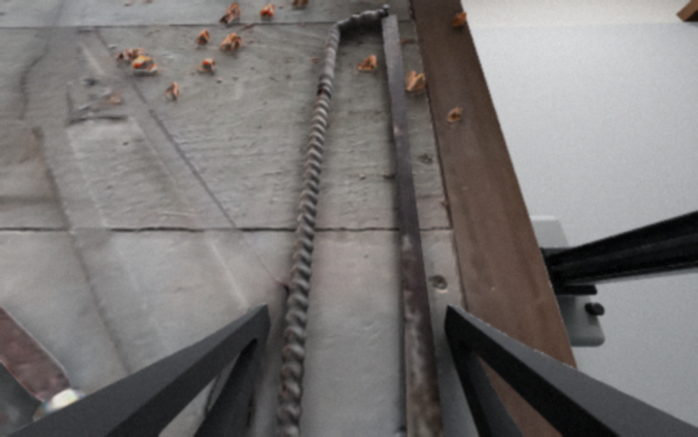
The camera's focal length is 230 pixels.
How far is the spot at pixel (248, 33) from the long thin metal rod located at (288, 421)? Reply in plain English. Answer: Straight line: 27.8 cm.
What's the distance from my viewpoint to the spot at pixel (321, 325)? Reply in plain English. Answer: The camera is 11.2 cm from the spot at pixel (321, 325).
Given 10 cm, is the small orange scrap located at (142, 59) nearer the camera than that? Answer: nope
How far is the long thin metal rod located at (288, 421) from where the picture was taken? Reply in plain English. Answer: The camera is 8.9 cm from the long thin metal rod located at (288, 421).
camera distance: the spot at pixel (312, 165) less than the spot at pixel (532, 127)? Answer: yep
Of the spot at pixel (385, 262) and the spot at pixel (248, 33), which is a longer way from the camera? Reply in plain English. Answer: The spot at pixel (248, 33) sits farther back.
